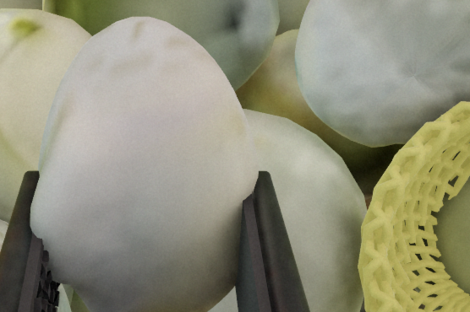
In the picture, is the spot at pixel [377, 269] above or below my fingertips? below
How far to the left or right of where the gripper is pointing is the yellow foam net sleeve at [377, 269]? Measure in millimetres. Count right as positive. +69
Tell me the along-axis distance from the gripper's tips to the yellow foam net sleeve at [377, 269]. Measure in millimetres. 33
